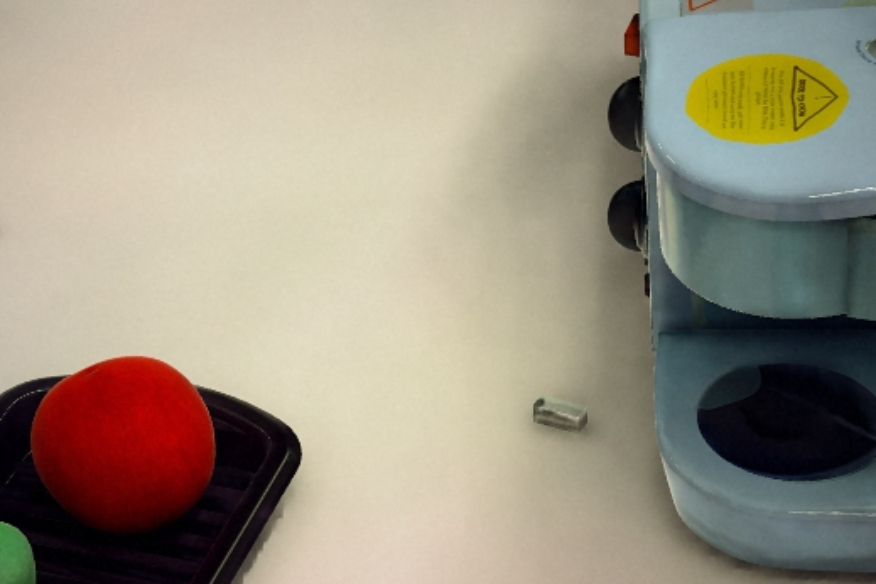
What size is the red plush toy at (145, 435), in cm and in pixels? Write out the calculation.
True size ≈ 7.9 cm
Endpoints: (45, 486), (205, 406)
Size in the image = √((205 − 45)² + (486 − 406)²) = 179 px
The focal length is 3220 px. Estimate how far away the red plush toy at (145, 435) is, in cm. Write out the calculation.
Distance = focal length × true size / size in the image = 3220 × 7.9 / 179 = 142.1 cm
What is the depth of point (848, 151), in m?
1.289
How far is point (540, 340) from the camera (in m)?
1.549
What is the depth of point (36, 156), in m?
1.711
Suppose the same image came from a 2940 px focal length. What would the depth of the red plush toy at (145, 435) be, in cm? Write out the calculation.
Distance = focal length × true size / size in the image = 2940 × 7.9 / 179 = 129.8 cm
